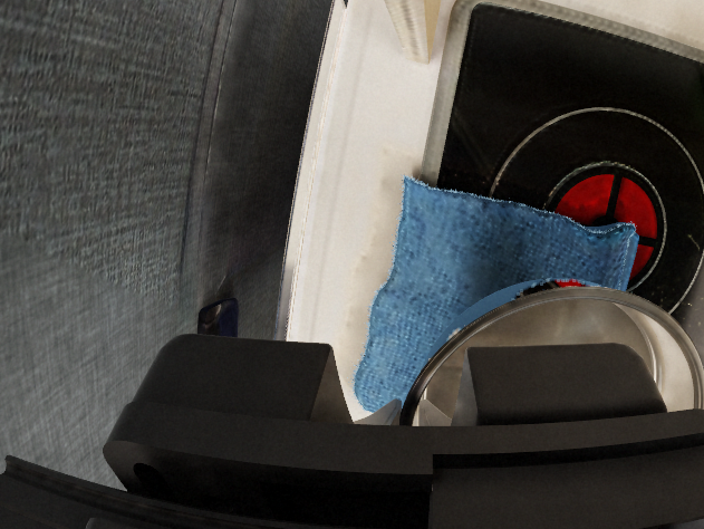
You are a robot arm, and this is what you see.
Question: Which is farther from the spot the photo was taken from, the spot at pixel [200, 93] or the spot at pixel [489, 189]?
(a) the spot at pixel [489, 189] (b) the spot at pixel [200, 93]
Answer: b

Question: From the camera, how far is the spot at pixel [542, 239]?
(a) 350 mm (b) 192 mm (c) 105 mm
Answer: b

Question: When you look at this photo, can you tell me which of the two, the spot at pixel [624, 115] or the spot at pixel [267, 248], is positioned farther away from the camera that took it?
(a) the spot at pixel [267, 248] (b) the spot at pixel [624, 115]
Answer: a

